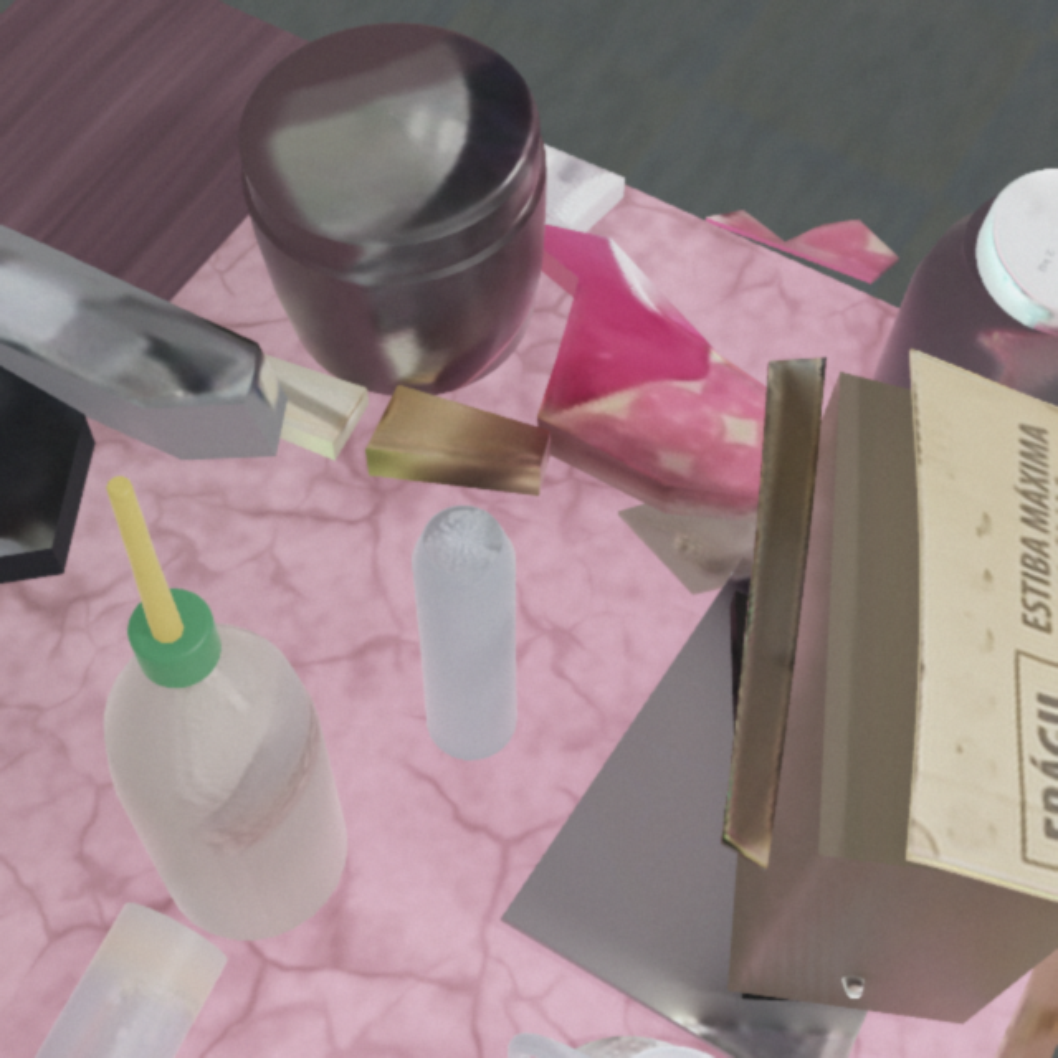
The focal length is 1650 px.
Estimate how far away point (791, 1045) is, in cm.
87.4
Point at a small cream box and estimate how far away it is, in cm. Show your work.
Position in the image: (309, 410)
Opposite edges: (295, 444), (319, 372)
Size in the image = sqrt((319 - 295)**2 + (444 - 372)**2) = 76 px
Physical size ~ 5.1 cm
Distance from the camera = focal length * physical size / size in the image = 1650 * 5.1 / 76 = 110.7 cm
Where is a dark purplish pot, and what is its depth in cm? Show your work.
Position in the image: (341, 142)
Opposite edges: (247, 209), (545, 209)
Size in the image = 545 - 247 = 298 px
Physical size ~ 17.5 cm
Distance from the camera = focal length * physical size / size in the image = 1650 * 17.5 / 298 = 96.9 cm
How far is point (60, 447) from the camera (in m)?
1.035
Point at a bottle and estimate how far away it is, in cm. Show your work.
Position in the image: (260, 822)
Opposite edges: (132, 823), (327, 748)
Size in the image = sqrt((327 - 132)**2 + (823 - 748)**2) = 209 px
Physical size ~ 9.8 cm
Distance from the camera = focal length * physical size / size in the image = 1650 * 9.8 / 209 = 77.4 cm
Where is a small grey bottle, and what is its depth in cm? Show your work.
Position in the image: (478, 576)
Opposite edges: (418, 633), (515, 632)
Size in the image = sqrt((515 - 418)**2 + (633 - 632)**2) = 97 px
Physical size ~ 5.1 cm
Distance from the camera = focal length * physical size / size in the image = 1650 * 5.1 / 97 = 86.8 cm
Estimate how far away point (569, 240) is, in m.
1.127
